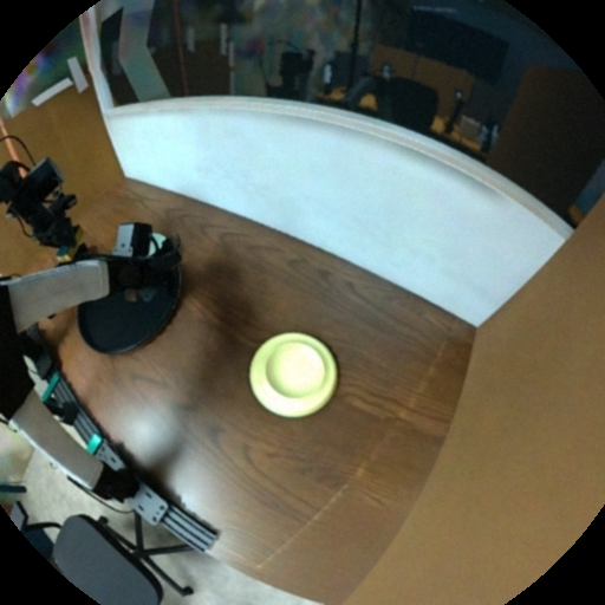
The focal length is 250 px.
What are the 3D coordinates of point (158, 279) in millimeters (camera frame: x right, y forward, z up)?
(-320, 495, 51)

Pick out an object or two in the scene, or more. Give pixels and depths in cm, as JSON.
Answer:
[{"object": "office chair", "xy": [171, 550], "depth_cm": 63.0}]

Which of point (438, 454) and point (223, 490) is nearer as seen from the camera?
point (223, 490)

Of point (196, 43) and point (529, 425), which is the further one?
point (196, 43)

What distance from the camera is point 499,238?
392 mm

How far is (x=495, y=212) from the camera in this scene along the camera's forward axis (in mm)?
360

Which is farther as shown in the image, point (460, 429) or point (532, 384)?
point (460, 429)

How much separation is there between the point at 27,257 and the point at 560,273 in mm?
1733

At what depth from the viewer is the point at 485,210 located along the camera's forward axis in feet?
1.224

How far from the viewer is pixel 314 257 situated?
694 mm

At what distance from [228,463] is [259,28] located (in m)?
0.903

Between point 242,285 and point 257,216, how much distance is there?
9.86 inches

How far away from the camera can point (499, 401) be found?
0.337 m

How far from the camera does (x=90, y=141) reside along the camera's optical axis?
65.9cm

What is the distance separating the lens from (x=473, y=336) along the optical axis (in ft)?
1.928

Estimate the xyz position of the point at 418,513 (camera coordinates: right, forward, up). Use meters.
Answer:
(0.232, 0.335, -0.420)

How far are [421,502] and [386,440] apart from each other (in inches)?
6.61

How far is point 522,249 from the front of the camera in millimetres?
371
